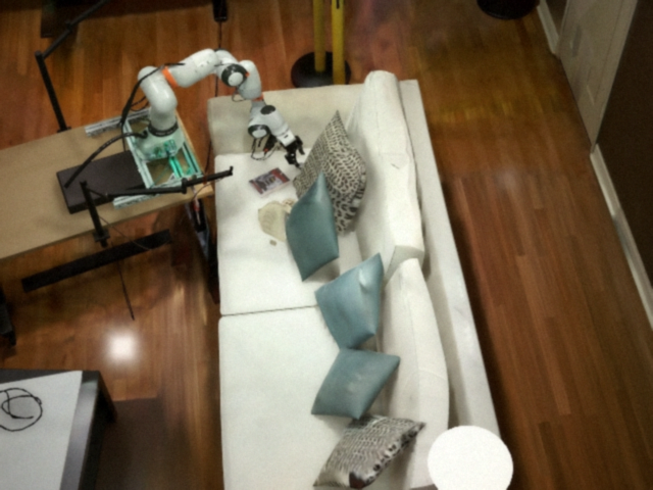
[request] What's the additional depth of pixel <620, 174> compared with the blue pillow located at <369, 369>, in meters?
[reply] 1.17m.
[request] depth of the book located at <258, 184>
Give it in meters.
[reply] 4.84m.
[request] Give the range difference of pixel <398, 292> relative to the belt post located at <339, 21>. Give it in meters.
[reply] -0.89m.
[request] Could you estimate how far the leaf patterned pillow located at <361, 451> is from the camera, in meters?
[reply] 3.81m.
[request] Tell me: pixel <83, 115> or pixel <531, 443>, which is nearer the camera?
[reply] Pixel <531, 443>.
